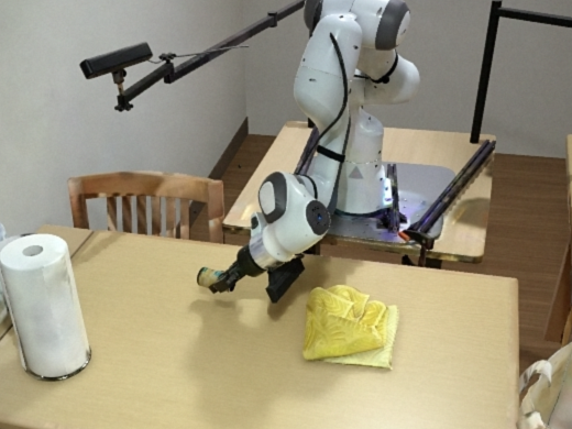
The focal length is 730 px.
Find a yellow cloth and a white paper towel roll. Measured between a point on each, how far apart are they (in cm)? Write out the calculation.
Yellow cloth: pixel (332, 325), depth ≈ 153.7 cm
White paper towel roll: pixel (53, 344), depth ≈ 151.4 cm
Difference in the image plane ≈ 58.9 cm
Depth difference = 153.7 − 151.4 = 2.3 cm
Distance = √(difference in the image plane² + depth difference²) = √(58.9² + 2.3²) = 58.9 cm
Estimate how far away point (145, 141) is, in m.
2.904
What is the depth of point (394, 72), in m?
1.713
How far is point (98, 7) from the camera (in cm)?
237.4
